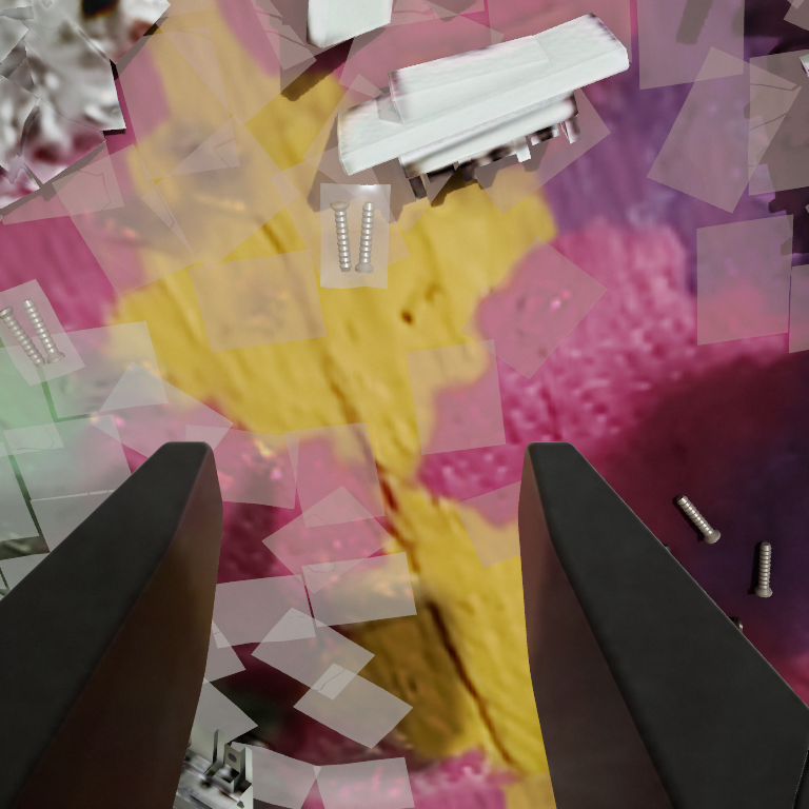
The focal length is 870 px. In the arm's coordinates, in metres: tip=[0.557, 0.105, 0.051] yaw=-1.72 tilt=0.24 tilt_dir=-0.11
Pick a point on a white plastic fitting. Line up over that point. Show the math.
White plastic fitting: at (434, 123)
Spot straight below the gripper: (394, 209)
Error right in the picture ≈ 0.008 m
Error up in the picture ≈ 0.021 m
Picture right, in the arm's axes = (cos(yaw), sin(yaw)) = (cos(-1.72), sin(-1.72)) = (-0.149, -0.989)
Picture up, in the arm's axes = (-sin(yaw), cos(yaw)) = (0.989, -0.149)
Move = error right * picture right + error up * picture up = 0.008 * (-0.149, -0.989) + 0.021 * (0.989, -0.149) = (0.020, -0.011) m
New position = tip + move = (0.557, 0.105) + (0.020, -0.011) = (0.577, 0.094) m
Distance to move = sqrt(0.020^2 + (-0.011)^2) = 0.023 m
Lined up already (within 0.02 m)? 0.023 >= 0.02, so no
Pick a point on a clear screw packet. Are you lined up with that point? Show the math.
Clear screw packet: at (344, 235)
Spot straight below the gripper: (394, 209)
Error right in the picture ≈ -0.011 m
Error up in the picture ≈ -0.005 m
Picture right, in the arm's axes = (cos(yaw), sin(yaw)) = (cos(-1.72), sin(-1.72)) = (-0.149, -0.989)
Picture up, in the arm's axes = (-sin(yaw), cos(yaw)) = (0.989, -0.149)
Move = error right * picture right + error up * picture up = -0.011 * (-0.149, -0.989) + (-0.005) * (0.989, -0.149) = (-0.003, 0.012) m
New position = tip + move = (0.557, 0.105) + (-0.003, 0.012) = (0.554, 0.117) m
Distance to move = sqrt((-0.003)^2 + 0.012^2) = 0.012 m
Lined up (within 0.02 m)? 0.012 < 0.02, so yes
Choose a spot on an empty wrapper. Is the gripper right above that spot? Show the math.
Empty wrapper: at (157, 406)
Spot straight below the gripper: (394, 209)
Error right in the picture ≈ -0.059 m
Error up in the picture ≈ -0.047 m
Picture right, in the arm's axes = (cos(yaw), sin(yaw)) = (cos(-1.72), sin(-1.72)) = (-0.149, -0.989)
Picture up, in the arm's axes = (-sin(yaw), cos(yaw)) = (0.989, -0.149)
Move = error right * picture right + error up * picture up = -0.059 * (-0.149, -0.989) + (-0.047) * (0.989, -0.149) = (-0.038, 0.065) m
New position = tip + move = (0.557, 0.105) + (-0.038, 0.065) = (0.519, 0.170) m
Distance to move = sqrt((-0.038)^2 + 0.065^2) = 0.075 m
Lined up (within 0.02 m)? 0.075 >= 0.02, so no
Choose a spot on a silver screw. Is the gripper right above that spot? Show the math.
Silver screw: at (708, 534)
Spot straight below the gripper: (394, 209)
Error right in the picture ≈ 0.080 m
Error up in the picture ≈ -0.082 m
Picture right, in the arm's axes = (cos(yaw), sin(yaw)) = (cos(-1.72), sin(-1.72)) = (-0.149, -0.989)
Picture up, in the arm's axes = (-sin(yaw), cos(yaw)) = (0.989, -0.149)
Move = error right * picture right + error up * picture up = 0.080 * (-0.149, -0.989) + (-0.082) * (0.989, -0.149) = (-0.093, -0.067) m
New position = tip + move = (0.557, 0.105) + (-0.093, -0.067) = (0.464, 0.038) m
Distance to move = sqrt((-0.093)^2 + (-0.067)^2) = 0.115 m
Lined up (within 0.02 m)? 0.115 >= 0.02, so no
